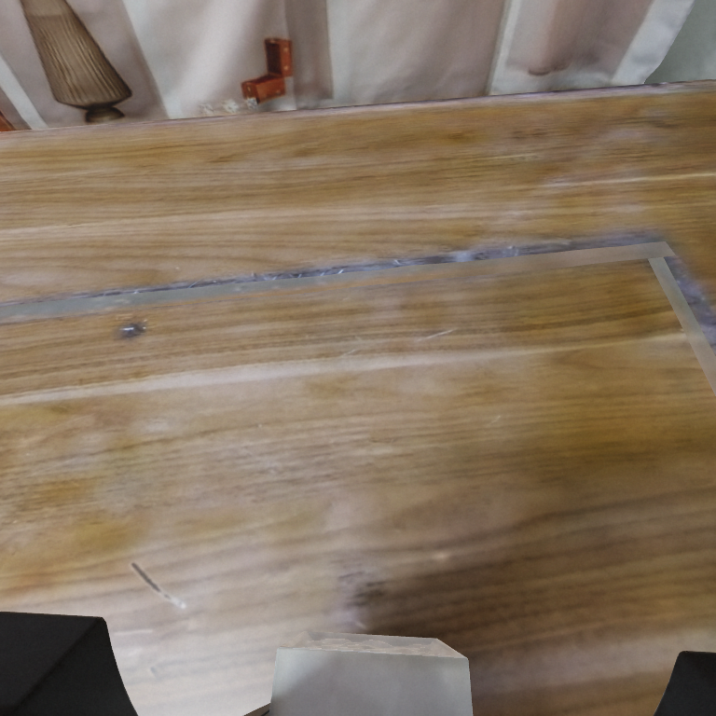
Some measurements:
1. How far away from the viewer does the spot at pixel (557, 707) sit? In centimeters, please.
17.4 cm
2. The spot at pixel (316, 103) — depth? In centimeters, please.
45.2 cm
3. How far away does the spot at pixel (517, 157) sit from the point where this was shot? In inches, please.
15.3 in
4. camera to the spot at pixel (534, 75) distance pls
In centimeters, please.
45.0 cm
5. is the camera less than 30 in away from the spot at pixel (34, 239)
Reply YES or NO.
YES
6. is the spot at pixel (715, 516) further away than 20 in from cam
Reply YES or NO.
NO
